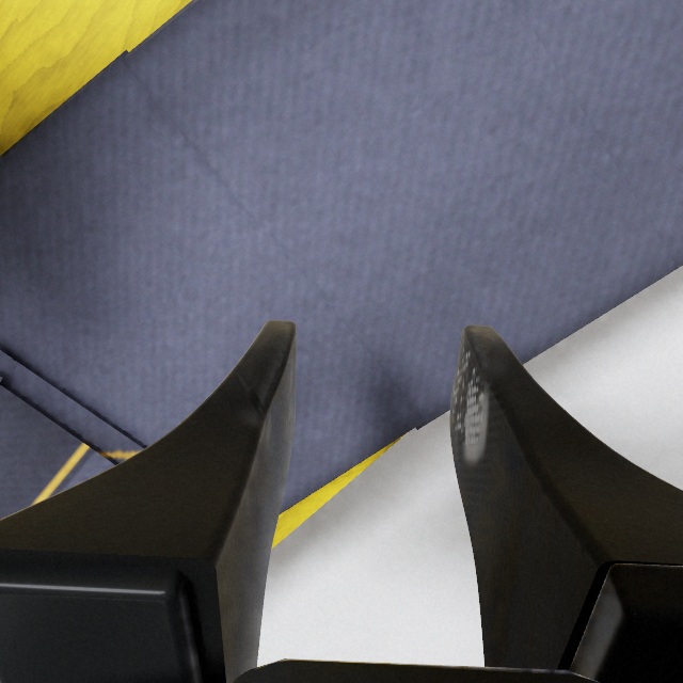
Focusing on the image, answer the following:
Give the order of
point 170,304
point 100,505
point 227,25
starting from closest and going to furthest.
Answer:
point 100,505 < point 227,25 < point 170,304

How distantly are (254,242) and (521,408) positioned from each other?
97mm

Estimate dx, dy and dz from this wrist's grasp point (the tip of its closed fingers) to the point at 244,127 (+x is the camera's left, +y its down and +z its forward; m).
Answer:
(0.030, -0.055, 0.031)

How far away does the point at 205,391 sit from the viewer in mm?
185

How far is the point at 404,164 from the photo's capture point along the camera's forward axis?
15.8 cm

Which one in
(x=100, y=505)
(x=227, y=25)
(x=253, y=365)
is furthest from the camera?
(x=227, y=25)

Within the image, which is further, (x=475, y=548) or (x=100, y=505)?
(x=475, y=548)

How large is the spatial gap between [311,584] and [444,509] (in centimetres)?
8.1

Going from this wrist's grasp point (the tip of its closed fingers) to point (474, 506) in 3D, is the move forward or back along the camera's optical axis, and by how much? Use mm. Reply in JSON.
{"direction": "back", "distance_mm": 19}

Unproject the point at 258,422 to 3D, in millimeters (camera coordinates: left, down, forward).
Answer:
(11, 11, 84)

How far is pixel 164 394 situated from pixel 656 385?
0.681ft

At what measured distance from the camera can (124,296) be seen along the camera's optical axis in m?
0.175

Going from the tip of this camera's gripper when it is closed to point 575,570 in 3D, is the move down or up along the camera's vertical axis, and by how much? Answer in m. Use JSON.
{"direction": "down", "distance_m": 0.019}

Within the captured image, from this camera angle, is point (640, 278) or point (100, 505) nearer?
point (100, 505)

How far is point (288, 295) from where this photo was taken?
17.2 cm

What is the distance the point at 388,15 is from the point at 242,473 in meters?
0.117

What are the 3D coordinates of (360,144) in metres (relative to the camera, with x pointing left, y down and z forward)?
(-0.005, -0.048, 0.157)

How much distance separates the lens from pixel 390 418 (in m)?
0.185

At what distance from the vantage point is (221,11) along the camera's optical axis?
147 mm

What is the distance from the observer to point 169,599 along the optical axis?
0.171 ft

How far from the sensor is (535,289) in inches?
6.63

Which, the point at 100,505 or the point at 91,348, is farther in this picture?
the point at 91,348

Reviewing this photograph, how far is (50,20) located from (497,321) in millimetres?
134

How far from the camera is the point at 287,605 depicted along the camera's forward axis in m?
0.335

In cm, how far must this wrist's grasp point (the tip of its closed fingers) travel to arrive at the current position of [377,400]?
5.9

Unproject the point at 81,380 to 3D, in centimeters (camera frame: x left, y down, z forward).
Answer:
(7.5, 1.1, 18.6)

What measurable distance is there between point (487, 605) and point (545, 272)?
0.096m
